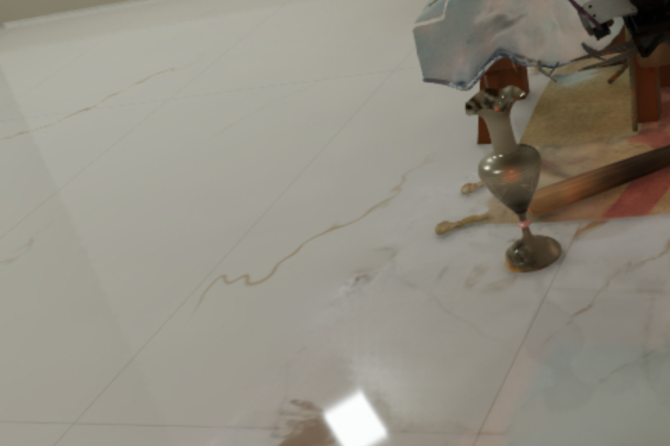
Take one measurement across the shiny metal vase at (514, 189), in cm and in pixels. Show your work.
Actual size ≈ 25.6 cm
Edges: (492, 88), (533, 271)
Size in the image = √((533 - 492)² + (271 - 88)²) = 188 px
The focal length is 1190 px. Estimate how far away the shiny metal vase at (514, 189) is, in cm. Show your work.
Depth = focal length × actual size / size in the image = 1190 × 25.6 / 188 = 162.0 cm
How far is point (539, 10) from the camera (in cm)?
190.0
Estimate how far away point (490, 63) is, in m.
1.892
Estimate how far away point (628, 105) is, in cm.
202.6
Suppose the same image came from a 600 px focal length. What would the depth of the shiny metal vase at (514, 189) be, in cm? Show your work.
Depth = focal length × actual size / size in the image = 600 × 25.6 / 188 = 81.7 cm
